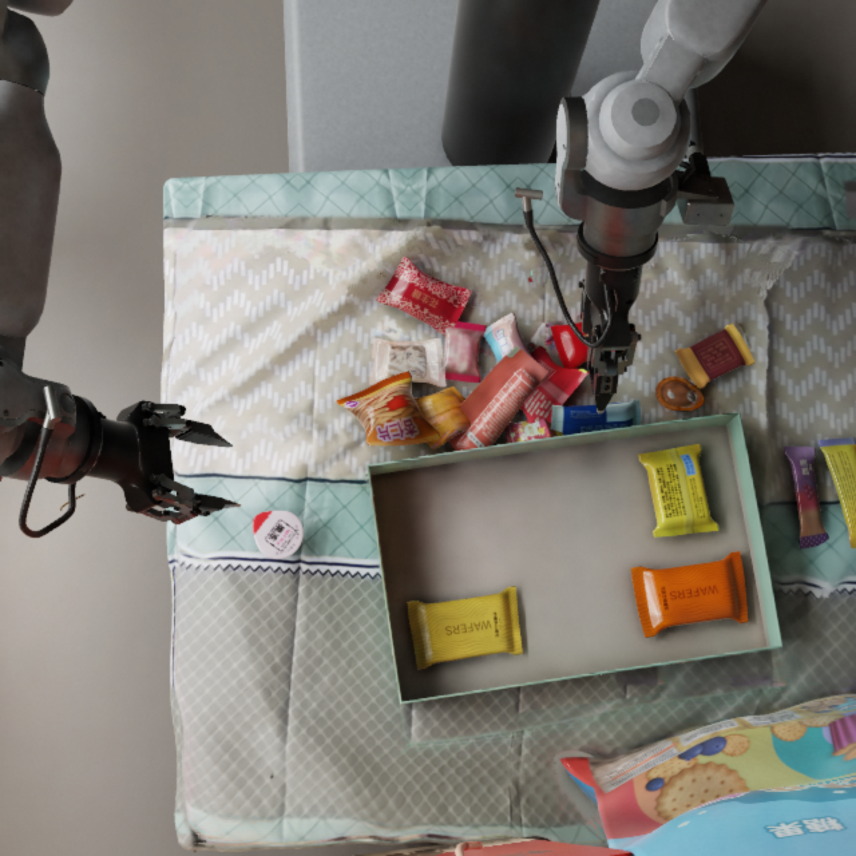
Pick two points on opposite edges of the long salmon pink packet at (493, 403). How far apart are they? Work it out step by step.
True size ≈ 4.6 cm
Edge pixels: (475, 389), (512, 418)
Size in the image = √((512 − 475)² + (418 − 389)²) = 47 px
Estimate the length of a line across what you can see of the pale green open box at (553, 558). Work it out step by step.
True size ≈ 36.4 cm
Edge pixels: (382, 584), (762, 528)
Size in the image = √((762 − 382)² + (584 − 528)²) = 384 px
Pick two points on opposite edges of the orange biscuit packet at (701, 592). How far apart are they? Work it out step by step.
True size ≈ 10.5 cm
Edge pixels: (636, 603), (744, 586)
Size in the image = √((744 − 636)² + (603 − 586)²) = 109 px
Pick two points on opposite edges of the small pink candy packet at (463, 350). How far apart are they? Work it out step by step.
True size ≈ 5.8 cm
Edge pixels: (460, 381), (466, 322)
Size in the image = √((466 − 460)² + (381 − 322)²) = 59 px
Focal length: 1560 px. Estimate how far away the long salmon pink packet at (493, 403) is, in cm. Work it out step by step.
Depth = focal length × true size ÷ size in the image = 1560 × 4.6 ÷ 47 = 152.7 cm
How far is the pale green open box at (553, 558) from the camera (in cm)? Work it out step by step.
Depth = focal length × true size ÷ size in the image = 1560 × 36.4 ÷ 384 = 147.9 cm
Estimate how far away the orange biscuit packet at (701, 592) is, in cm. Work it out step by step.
Depth = focal length × true size ÷ size in the image = 1560 × 10.5 ÷ 109 = 150.3 cm
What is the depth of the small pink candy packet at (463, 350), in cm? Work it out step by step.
Depth = focal length × true size ÷ size in the image = 1560 × 5.8 ÷ 59 = 153.4 cm
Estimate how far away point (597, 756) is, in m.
1.45
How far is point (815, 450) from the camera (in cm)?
150.8
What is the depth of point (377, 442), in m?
1.46
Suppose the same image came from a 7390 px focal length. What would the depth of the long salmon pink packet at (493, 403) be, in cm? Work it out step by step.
Depth = focal length × true size ÷ size in the image = 7390 × 4.6 ÷ 47 = 723.3 cm
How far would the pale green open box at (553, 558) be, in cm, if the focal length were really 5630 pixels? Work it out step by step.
Depth = focal length × true size ÷ size in the image = 5630 × 36.4 ÷ 384 = 533.7 cm
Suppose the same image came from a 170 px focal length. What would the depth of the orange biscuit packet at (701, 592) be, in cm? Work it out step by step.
Depth = focal length × true size ÷ size in the image = 170 × 10.5 ÷ 109 = 16.4 cm
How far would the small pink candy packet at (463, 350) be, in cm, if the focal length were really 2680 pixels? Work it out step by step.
Depth = focal length × true size ÷ size in the image = 2680 × 5.8 ÷ 59 = 263.5 cm
